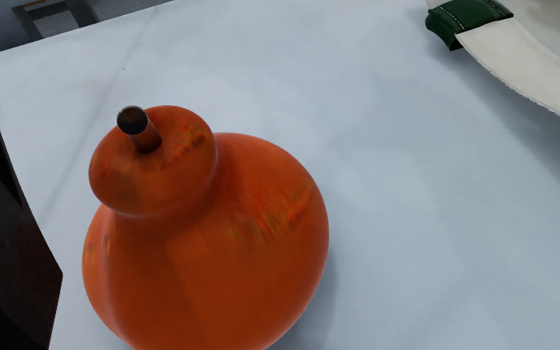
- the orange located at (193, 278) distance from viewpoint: 3.5 inches
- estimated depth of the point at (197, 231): 3.7 inches
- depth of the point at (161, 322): 3.6 inches
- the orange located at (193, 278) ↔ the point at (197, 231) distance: 0.5 inches
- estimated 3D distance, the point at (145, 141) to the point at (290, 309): 2.3 inches
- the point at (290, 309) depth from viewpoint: 3.9 inches
